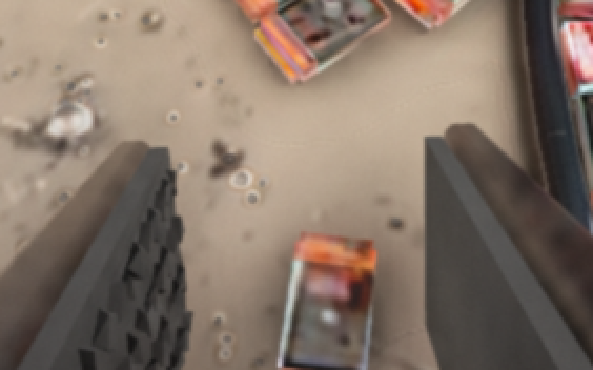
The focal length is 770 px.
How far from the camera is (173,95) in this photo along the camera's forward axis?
0.410 ft

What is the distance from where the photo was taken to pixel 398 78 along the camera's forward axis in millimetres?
126

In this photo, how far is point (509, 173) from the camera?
7.0cm

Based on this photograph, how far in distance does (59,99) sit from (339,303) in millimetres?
56

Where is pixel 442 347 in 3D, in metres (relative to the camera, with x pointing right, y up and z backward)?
(0.016, -0.017, -0.083)

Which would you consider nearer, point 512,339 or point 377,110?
point 512,339

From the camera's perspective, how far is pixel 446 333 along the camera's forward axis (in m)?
0.08

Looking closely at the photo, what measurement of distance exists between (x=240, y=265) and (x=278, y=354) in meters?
0.01

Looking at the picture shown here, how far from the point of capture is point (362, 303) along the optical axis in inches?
4.24

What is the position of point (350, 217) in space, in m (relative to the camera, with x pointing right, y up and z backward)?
(0.008, -0.005, -0.118)

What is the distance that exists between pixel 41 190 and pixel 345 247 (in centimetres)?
4.8

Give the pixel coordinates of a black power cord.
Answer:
[547, 120]

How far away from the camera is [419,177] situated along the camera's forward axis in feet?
0.39

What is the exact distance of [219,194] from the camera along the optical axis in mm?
119

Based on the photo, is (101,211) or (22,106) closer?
(101,211)

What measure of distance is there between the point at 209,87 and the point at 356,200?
0.100 feet

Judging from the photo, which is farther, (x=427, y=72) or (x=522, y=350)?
(x=427, y=72)

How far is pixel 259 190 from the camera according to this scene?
0.391 ft
